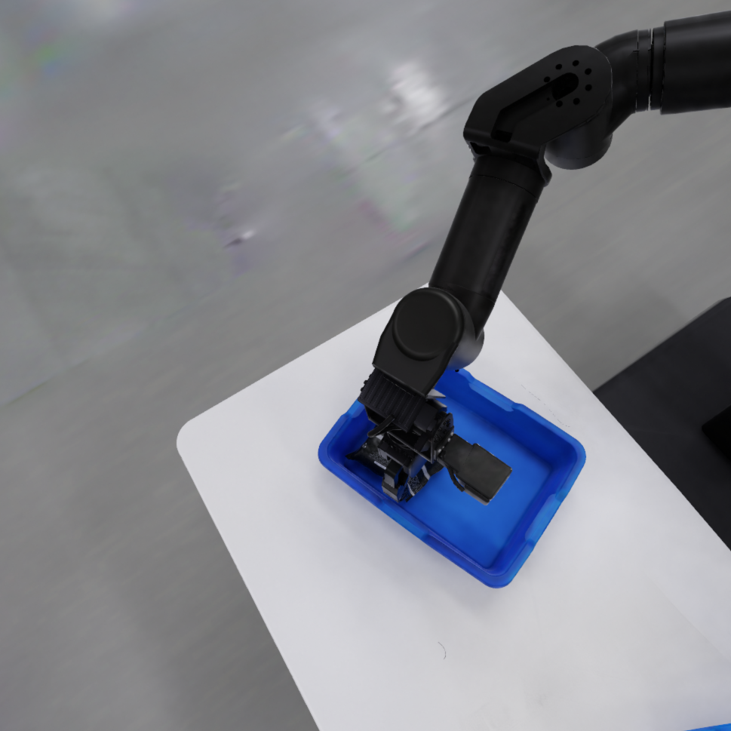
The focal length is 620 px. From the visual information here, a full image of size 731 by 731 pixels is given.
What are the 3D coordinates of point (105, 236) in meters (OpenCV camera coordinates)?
(-0.884, -0.440, 2.120)

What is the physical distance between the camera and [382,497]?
2.940ft

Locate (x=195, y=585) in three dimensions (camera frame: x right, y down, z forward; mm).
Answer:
(-448, 576, 1640)

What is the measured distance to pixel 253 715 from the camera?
150.9cm

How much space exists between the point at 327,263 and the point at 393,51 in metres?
0.97

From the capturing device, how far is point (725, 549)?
2.890 feet

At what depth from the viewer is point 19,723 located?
153.7 centimetres

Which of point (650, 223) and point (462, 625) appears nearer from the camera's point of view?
point (462, 625)

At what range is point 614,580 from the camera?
0.88 meters

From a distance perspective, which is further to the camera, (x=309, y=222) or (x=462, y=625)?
(x=309, y=222)

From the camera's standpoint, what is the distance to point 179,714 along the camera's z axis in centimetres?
152.1

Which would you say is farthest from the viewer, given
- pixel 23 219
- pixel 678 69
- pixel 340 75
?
pixel 340 75

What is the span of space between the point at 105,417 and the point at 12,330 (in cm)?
47.1

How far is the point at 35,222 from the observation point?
216.6cm

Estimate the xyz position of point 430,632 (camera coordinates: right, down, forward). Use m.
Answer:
(0.089, 0.369, 0.865)

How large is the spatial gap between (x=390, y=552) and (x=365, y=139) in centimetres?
169.0

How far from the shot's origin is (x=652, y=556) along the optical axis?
88.4 cm

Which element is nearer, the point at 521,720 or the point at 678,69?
the point at 678,69

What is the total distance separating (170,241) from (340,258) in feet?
1.92

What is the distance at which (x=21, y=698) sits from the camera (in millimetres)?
1559

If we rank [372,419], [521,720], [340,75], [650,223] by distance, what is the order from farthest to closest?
[340,75], [650,223], [521,720], [372,419]

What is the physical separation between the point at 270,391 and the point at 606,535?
55.6cm

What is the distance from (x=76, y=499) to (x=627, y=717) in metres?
1.49
